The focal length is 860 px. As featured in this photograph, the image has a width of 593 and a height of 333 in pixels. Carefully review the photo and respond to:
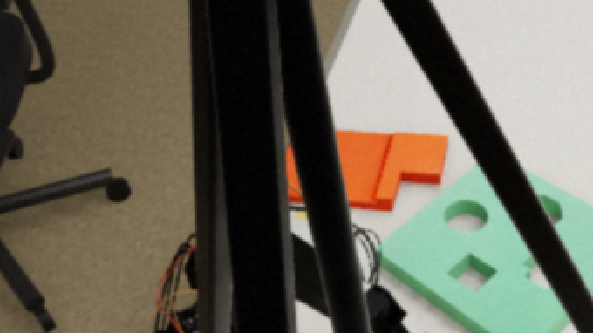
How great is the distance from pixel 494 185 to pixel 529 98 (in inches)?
24.15

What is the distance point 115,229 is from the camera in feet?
6.461

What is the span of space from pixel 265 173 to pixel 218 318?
0.315 meters

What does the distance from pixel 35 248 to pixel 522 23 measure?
1306 mm

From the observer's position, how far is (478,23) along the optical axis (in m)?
1.080

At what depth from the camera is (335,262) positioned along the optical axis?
0.399m

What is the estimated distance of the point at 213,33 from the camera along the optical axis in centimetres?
27.3

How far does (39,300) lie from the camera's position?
1.745 m

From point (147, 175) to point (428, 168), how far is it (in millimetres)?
1302

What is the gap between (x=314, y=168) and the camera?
358mm

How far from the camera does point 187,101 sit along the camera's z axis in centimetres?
227.0

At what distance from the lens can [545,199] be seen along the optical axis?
0.827 m

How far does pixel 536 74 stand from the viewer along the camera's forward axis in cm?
98.9

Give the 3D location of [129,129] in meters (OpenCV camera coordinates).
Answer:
(-0.429, -0.096, 2.224)

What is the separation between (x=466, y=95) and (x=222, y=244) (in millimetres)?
210

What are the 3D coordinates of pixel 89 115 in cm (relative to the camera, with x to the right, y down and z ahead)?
(-55.0, -13.7, 229.5)

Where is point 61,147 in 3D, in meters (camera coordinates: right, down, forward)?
(-0.601, -0.051, 2.218)
